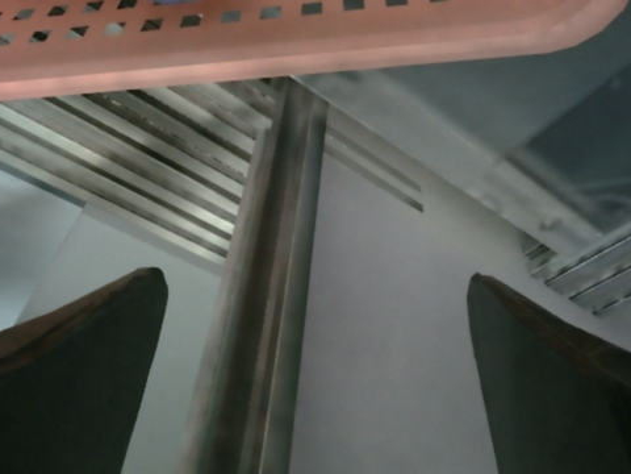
Is the gripper going to be short of pixel 435,41 even after moving 10 centimetres in the direction it points? Yes or no?
No
Say whether the arm needs to shift left or right to align with pixel 613,157.
right
which way to nudge the arm for pixel 435,41, left or right
right
